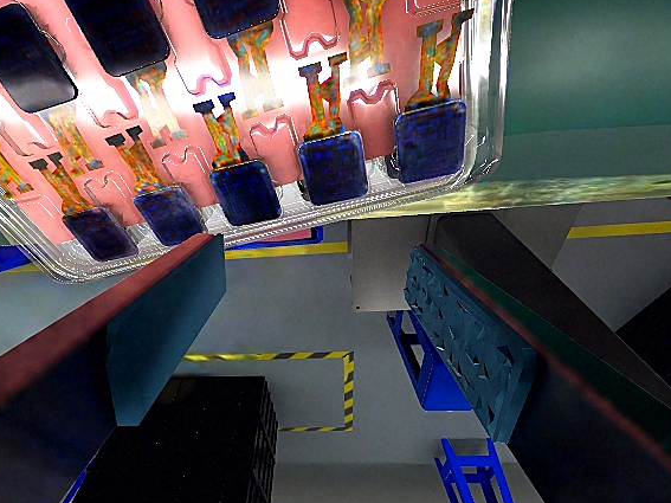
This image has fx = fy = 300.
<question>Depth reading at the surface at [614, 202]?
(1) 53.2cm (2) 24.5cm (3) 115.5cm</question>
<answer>3</answer>
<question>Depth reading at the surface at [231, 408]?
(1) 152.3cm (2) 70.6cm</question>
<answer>1</answer>
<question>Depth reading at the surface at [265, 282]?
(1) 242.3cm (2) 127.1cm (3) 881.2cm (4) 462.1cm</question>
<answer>2</answer>
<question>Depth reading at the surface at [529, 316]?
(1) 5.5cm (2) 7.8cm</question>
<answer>1</answer>
